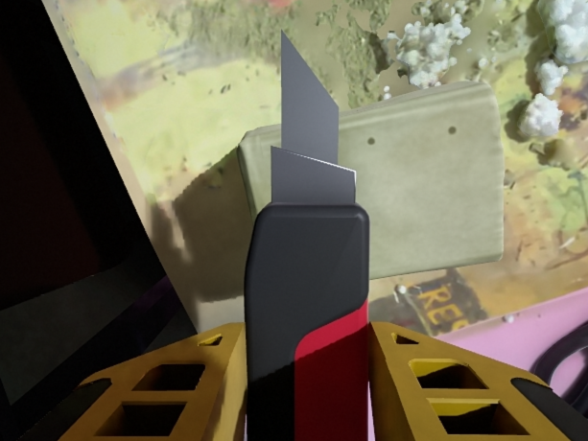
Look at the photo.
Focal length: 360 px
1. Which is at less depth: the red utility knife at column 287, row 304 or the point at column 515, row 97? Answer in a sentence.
The red utility knife at column 287, row 304 is closer to the camera.
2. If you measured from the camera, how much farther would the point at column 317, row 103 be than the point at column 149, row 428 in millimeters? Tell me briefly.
About 26 mm further away.
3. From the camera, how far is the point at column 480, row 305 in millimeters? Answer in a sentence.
It's 218 mm away.
